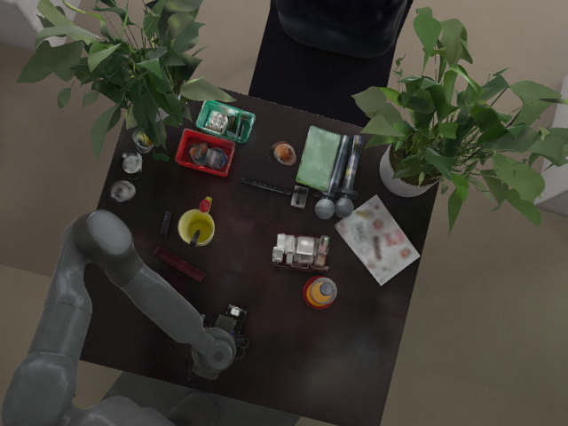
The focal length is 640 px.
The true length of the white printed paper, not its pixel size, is 20cm.
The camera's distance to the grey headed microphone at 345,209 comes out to 172cm.
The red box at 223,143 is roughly 10cm across.
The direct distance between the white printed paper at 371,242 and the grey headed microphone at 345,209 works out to 13cm.
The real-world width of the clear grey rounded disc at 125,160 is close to 6cm.
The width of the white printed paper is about 14cm.
